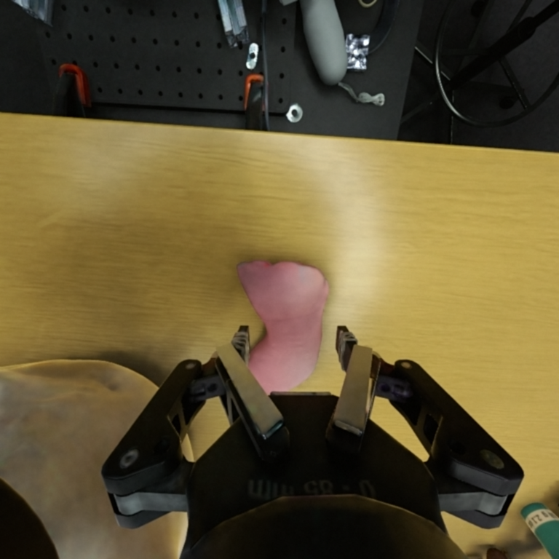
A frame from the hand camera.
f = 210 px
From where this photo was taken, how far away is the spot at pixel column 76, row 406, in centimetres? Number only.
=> 13.0
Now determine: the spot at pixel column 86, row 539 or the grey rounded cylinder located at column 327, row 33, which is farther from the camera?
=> grey rounded cylinder located at column 327, row 33
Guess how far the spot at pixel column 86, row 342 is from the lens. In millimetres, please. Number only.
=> 221
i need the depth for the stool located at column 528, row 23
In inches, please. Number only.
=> 24.3
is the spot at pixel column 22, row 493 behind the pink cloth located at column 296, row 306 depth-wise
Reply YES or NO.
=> NO
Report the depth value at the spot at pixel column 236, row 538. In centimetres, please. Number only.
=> 4.1
